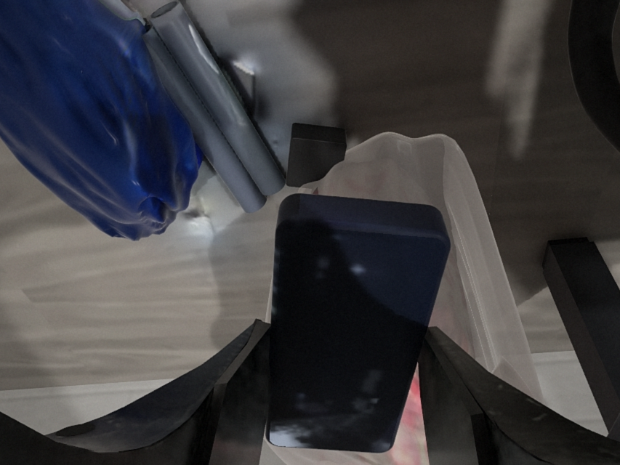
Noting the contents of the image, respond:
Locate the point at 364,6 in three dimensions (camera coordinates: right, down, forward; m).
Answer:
(0.038, -0.157, 0.359)

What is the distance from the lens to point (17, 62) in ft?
1.023

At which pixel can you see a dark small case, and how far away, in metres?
[370, 267], 0.121 metres

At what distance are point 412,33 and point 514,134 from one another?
0.419 ft

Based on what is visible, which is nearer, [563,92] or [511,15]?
[511,15]

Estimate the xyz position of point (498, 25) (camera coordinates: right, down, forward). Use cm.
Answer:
(13.5, -14.8, 36.6)

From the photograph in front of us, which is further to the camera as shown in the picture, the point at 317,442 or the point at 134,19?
the point at 134,19

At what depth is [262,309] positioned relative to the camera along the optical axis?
1.954 feet

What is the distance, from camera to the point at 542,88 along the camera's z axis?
39.9 cm

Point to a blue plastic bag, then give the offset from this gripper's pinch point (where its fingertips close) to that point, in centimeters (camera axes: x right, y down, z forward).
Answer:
(134, 139), offset (-11.5, -8.0, 17.3)

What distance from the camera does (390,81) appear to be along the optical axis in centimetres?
39.8

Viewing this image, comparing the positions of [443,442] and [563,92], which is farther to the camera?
[563,92]

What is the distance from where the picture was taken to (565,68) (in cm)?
38.7

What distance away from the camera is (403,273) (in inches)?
4.78

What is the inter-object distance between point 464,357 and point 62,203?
0.463 meters

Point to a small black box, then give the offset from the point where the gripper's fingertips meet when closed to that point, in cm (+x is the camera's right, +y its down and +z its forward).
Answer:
(308, 160), offset (-1.0, -8.3, 28.0)

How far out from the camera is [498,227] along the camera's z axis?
50.1 cm

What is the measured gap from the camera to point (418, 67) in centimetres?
38.9

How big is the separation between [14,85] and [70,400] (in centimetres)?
51.4

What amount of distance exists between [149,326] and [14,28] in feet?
1.290
